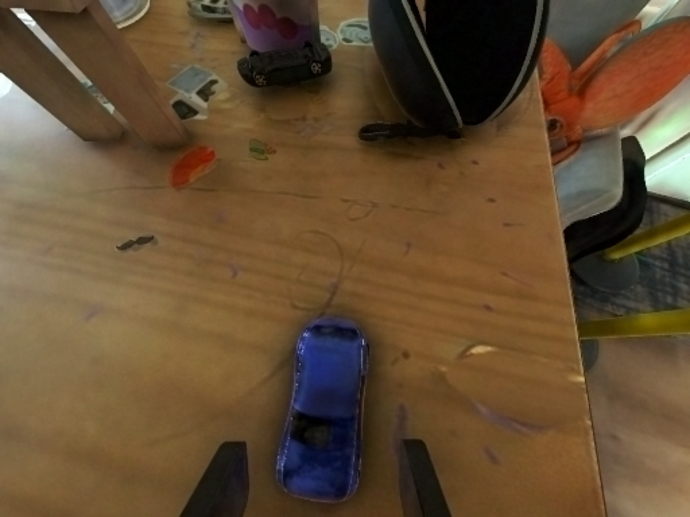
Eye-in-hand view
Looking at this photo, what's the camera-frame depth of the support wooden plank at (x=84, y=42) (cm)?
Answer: Looks like 11.5 centimeters.
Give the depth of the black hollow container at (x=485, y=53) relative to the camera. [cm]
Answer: About 18.3 centimeters from the camera.
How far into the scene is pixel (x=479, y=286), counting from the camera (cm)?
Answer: 13.6 centimeters.
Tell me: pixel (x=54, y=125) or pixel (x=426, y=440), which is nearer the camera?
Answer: Pixel (x=426, y=440) is nearer the lens.
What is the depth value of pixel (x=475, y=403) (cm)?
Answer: That's 11.4 centimeters.
